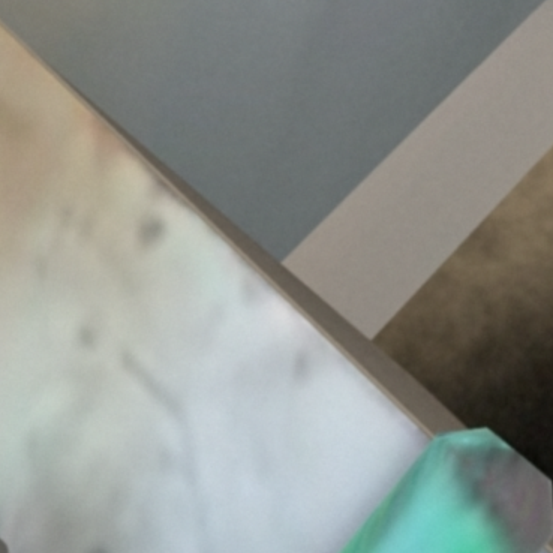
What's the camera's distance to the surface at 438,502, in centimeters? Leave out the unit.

13.0

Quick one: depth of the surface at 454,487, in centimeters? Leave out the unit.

13.0

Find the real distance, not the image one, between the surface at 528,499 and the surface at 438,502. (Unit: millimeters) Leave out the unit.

12

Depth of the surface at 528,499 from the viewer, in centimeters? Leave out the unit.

12.9

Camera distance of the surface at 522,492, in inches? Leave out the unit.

5.1

